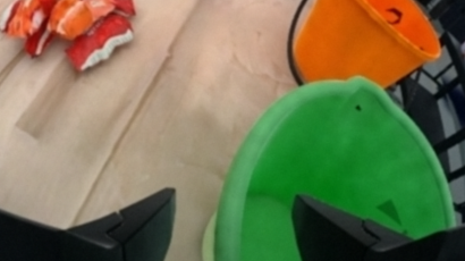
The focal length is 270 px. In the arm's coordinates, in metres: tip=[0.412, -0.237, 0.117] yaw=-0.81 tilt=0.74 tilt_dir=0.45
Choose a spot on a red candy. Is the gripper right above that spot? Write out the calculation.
Red candy: pixel (99, 32)
Spot straight below the gripper: (177, 225)
Error right in the image ~ -0.109 m
Error up in the image ~ 0.168 m
Image right, in the arm's axes = (cos(yaw), sin(yaw)) = (cos(-0.81), sin(-0.81)) = (0.689, -0.724)
Image up, in the arm's axes = (-sin(yaw), cos(yaw)) = (0.724, 0.689)
Move = error right * image right + error up * image up = -0.109 * (0.689, -0.724) + 0.168 * (0.724, 0.689) = (0.047, 0.195) m
Goal = tip + move = (0.412, -0.237) + (0.047, 0.195) = (0.459, -0.042) m
Distance to move = sqrt(0.047**2 + 0.195**2) = 0.201 m
Lined up (within 0.02 m)? 0.201 >= 0.02, so no
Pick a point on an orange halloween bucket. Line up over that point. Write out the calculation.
Orange halloween bucket: pixel (358, 5)
Spot straight below the gripper: (177, 225)
Error right in the image ~ 0.128 m
Error up in the image ~ 0.183 m
Image right, in the arm's axes = (cos(yaw), sin(yaw)) = (cos(-0.81), sin(-0.81)) = (0.689, -0.724)
Image up, in the arm's axes = (-sin(yaw), cos(yaw)) = (0.724, 0.689)
Move = error right * image right + error up * image up = 0.128 * (0.689, -0.724) + 0.183 * (0.724, 0.689) = (0.221, 0.033) m
Goal = tip + move = (0.412, -0.237) + (0.221, 0.033) = (0.633, -0.204) m
Distance to move = sqrt(0.221**2 + 0.033**2) = 0.223 m
Lined up before moving (within 0.02 m)? 0.223 >= 0.02, so no
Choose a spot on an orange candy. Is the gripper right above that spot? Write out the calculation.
Orange candy: pixel (68, 10)
Spot straight below the gripper: (177, 225)
Error right in the image ~ -0.143 m
Error up in the image ~ 0.170 m
Image right, in the arm's axes = (cos(yaw), sin(yaw)) = (cos(-0.81), sin(-0.81)) = (0.689, -0.724)
Image up, in the arm's axes = (-sin(yaw), cos(yaw)) = (0.724, 0.689)
Move = error right * image right + error up * image up = -0.143 * (0.689, -0.724) + 0.170 * (0.724, 0.689) = (0.025, 0.221) m
Goal = tip + move = (0.412, -0.237) + (0.025, 0.221) = (0.437, -0.016) m
Distance to move = sqrt(0.025**2 + 0.221**2) = 0.222 m
Lined up (within 0.02 m)? 0.222 >= 0.02, so no
